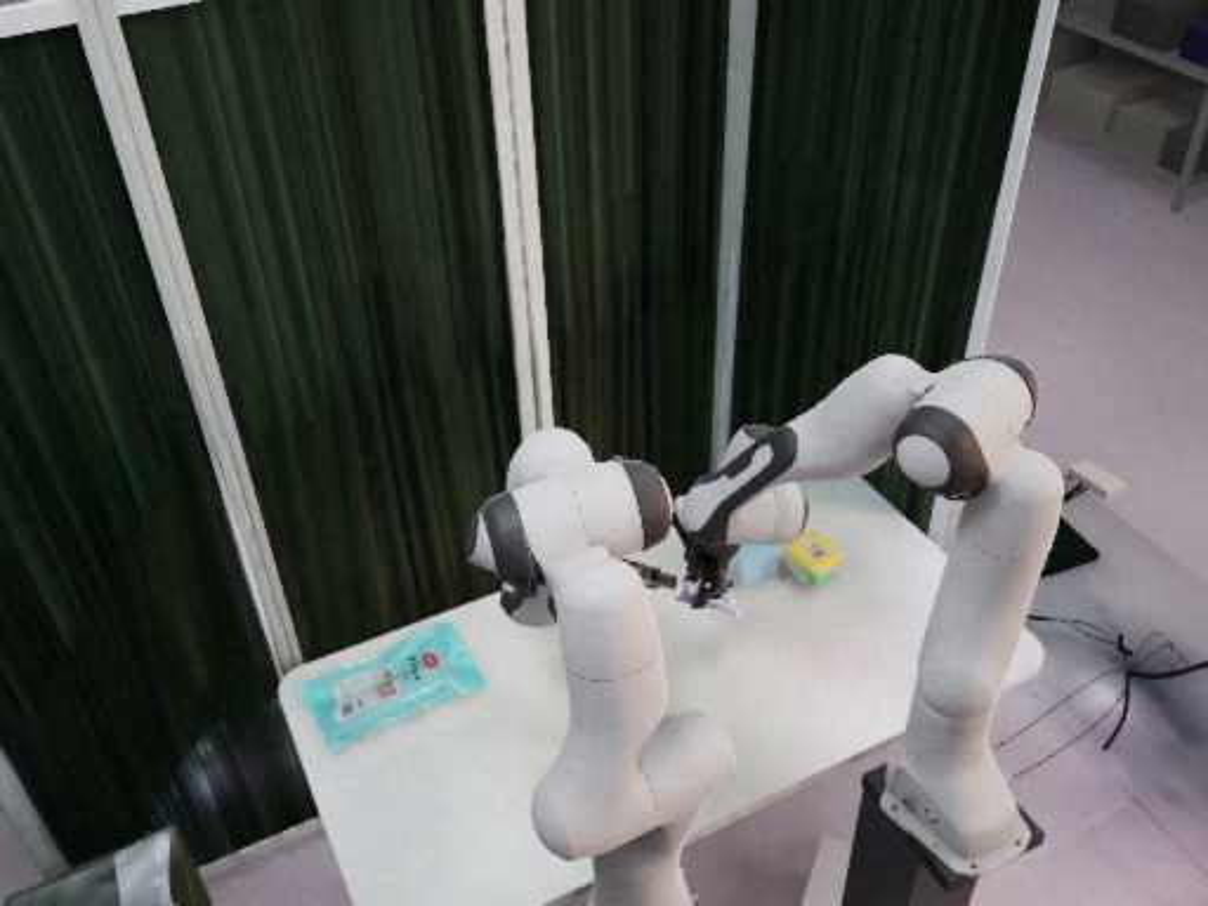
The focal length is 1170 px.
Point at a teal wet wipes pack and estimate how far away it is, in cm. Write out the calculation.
Position in the image: (425, 659)
Edges: (313, 719), (469, 649)
Span in the image = √((469 - 313)² + (719 - 649)²) = 171 px
Real span ≈ 27.8 cm
Distance from the camera = focal length × real span / span in the image = 1170 × 27.8 / 171 = 190.2 cm
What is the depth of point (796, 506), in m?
1.66
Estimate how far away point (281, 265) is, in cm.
173.1
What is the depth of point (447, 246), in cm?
184.7
